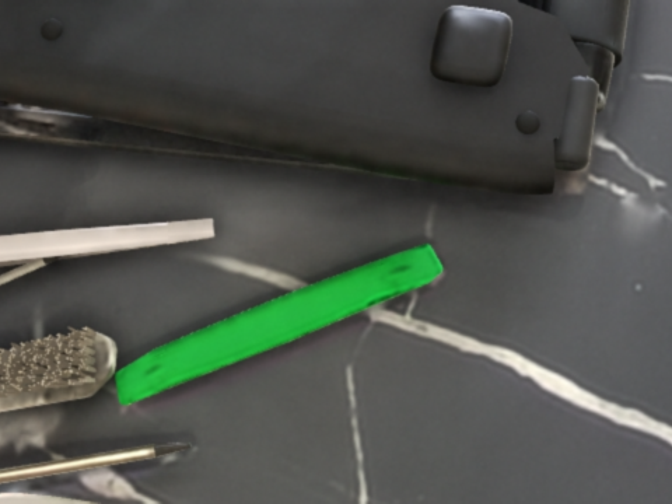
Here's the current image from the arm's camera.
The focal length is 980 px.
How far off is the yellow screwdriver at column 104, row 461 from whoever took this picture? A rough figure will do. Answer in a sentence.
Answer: I'd estimate 0.24 m.
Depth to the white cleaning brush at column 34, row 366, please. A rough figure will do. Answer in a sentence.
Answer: That's 0.24 m.
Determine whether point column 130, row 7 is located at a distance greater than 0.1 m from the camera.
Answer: Yes.
